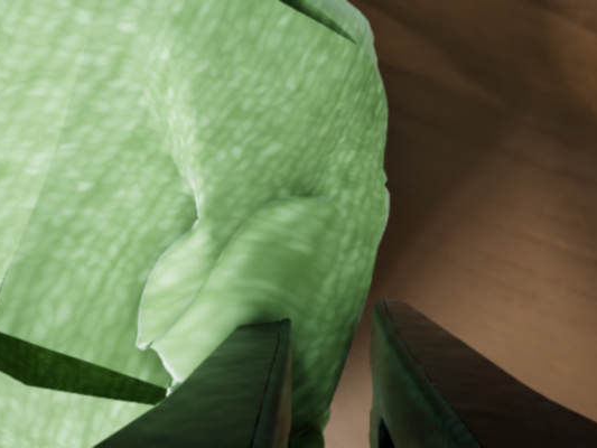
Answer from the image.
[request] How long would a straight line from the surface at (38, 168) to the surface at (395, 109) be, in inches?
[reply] About 3.6 inches
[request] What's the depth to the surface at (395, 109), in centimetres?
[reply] About 14.9 centimetres
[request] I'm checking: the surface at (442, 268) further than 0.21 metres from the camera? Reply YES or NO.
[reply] NO
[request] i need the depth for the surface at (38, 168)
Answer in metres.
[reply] About 0.076 metres
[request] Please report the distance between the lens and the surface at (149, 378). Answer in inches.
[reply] About 3.2 inches
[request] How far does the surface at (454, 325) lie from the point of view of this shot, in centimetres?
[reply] About 14.8 centimetres
